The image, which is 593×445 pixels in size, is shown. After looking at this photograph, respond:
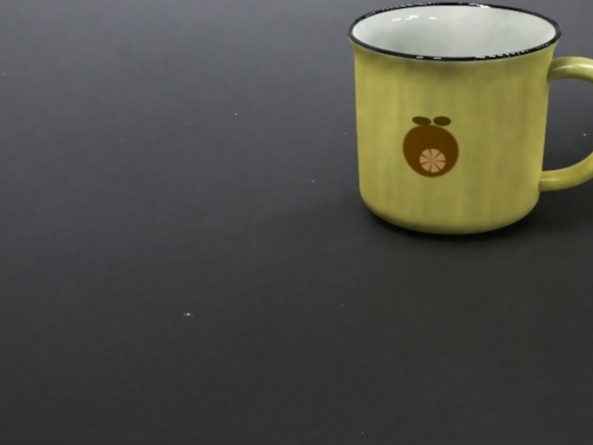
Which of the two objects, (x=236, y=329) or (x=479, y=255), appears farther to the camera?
(x=479, y=255)

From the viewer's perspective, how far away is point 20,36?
2.876 ft

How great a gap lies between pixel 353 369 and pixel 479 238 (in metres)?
0.125

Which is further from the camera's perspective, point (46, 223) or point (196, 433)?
point (46, 223)

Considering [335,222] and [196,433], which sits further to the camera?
[335,222]

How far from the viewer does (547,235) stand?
0.534 metres

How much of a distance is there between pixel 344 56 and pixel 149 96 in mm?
145

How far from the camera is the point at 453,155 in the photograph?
20.12 inches

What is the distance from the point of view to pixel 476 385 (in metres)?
0.421

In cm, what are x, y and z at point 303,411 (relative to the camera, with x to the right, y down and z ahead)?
(0.3, 6.6, 41.0)

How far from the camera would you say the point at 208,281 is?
1.649 ft

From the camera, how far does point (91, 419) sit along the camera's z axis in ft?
1.344

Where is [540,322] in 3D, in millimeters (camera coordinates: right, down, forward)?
(96, 39, 461)

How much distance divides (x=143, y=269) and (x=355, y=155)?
164 millimetres

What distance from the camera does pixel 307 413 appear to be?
1.340 ft

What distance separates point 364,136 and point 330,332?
11.5cm

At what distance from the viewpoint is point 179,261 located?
52.2 centimetres

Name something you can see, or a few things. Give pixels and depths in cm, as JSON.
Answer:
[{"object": "yellow mug", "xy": [477, 122], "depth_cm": 50.5}]
